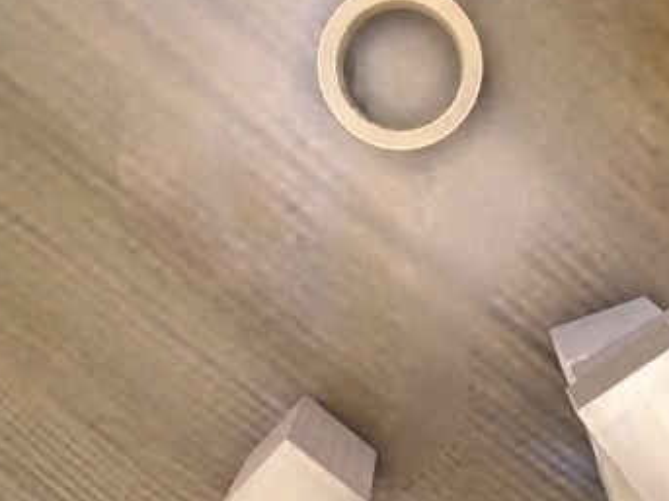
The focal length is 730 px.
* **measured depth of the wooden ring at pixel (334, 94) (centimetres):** 18.8
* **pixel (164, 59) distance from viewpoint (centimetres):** 20.8
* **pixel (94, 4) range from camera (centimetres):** 20.8
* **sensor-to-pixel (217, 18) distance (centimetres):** 20.4
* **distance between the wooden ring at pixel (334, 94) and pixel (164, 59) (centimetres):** 5.1
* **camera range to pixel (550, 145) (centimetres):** 19.7
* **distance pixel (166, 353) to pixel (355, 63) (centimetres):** 10.1
